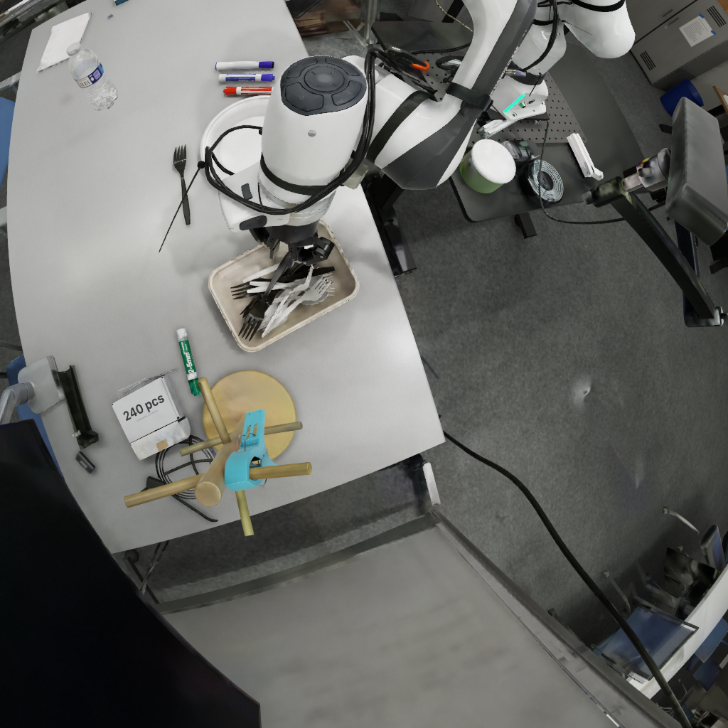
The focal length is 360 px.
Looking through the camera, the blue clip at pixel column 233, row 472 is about 0.29 metres away.
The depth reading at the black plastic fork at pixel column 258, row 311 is 0.57 metres.
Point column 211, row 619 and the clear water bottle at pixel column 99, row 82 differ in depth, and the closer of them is the clear water bottle at pixel column 99, row 82.
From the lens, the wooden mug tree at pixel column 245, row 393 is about 0.58 metres away.
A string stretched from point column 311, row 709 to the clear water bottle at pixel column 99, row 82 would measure 1.47 metres.
